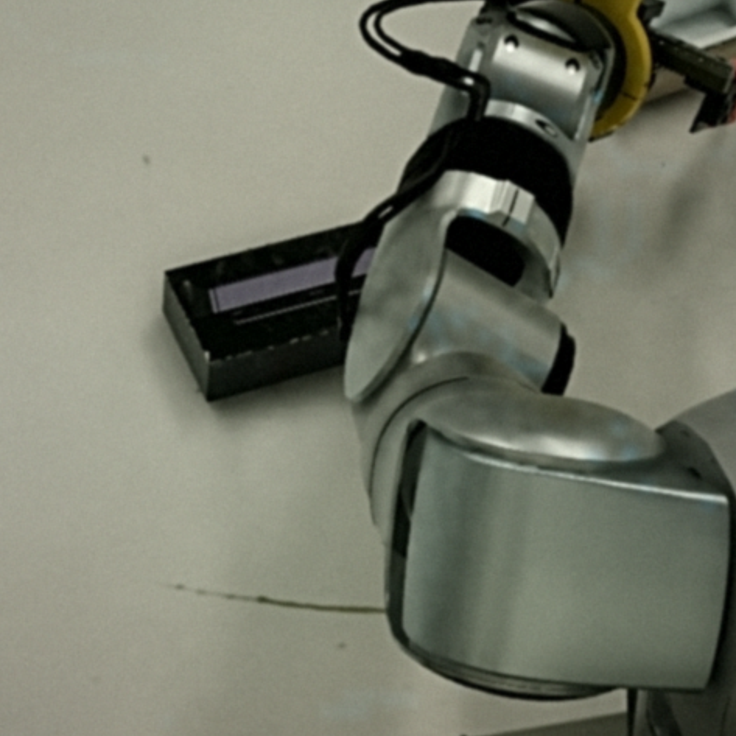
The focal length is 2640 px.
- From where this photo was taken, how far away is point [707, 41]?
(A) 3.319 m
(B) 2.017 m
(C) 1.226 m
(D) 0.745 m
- (C) 1.226 m
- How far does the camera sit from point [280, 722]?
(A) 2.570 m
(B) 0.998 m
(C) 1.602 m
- (B) 0.998 m
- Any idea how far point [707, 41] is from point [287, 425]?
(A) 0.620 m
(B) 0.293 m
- (B) 0.293 m
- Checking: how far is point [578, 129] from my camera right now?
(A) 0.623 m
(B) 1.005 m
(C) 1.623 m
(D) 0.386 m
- (B) 1.005 m
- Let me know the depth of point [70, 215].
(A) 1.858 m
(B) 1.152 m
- (B) 1.152 m
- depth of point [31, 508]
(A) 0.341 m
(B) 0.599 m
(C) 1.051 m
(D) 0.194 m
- (C) 1.051 m
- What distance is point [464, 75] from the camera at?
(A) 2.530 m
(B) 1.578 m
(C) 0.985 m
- (C) 0.985 m
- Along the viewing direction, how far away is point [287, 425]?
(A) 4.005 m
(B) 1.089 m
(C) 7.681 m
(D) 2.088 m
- (B) 1.089 m
